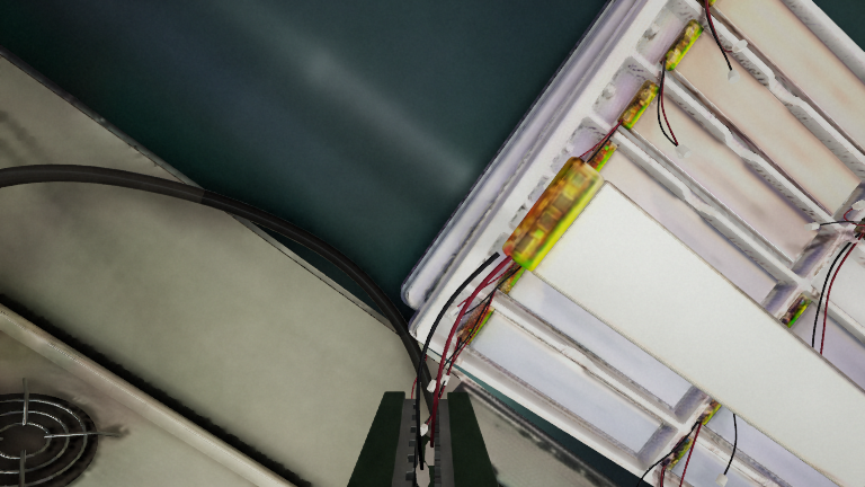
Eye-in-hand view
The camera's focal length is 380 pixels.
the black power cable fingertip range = 17.6 cm.
